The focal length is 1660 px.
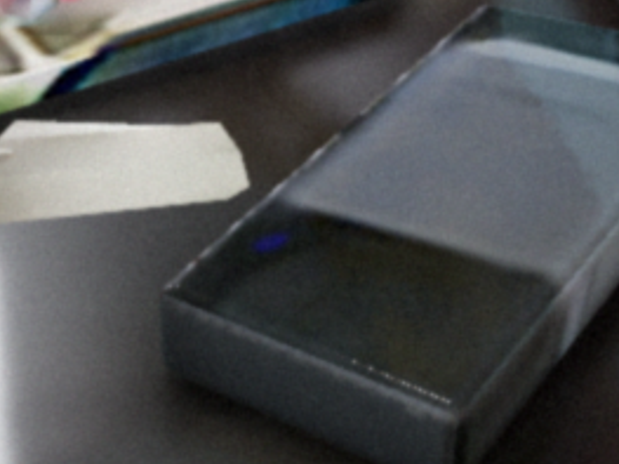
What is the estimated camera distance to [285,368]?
0.243 metres

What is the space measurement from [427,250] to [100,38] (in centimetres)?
11.6

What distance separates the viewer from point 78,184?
0.249 meters

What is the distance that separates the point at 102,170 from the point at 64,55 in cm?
10.1

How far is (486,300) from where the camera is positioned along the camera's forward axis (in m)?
0.252

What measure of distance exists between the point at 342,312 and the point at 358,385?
0.052 ft

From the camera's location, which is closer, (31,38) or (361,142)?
(361,142)

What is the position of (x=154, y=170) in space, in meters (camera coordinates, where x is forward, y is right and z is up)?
(0.249, -0.023, 0.009)

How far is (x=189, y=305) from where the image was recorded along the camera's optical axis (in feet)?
0.822

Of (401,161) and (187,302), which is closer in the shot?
(187,302)

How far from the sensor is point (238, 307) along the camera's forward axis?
24.8 cm

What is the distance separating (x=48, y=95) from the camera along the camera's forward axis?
342 millimetres

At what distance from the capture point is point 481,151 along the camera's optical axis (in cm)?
29.3

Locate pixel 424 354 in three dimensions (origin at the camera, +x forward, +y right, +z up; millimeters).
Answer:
(239, 16, -17)

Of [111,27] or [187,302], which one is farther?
[111,27]

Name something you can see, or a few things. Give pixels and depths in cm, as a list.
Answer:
- black rectangular box [363,307]: 24.9 cm

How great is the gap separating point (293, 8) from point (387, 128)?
82 millimetres

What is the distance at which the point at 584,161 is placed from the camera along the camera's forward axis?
290mm
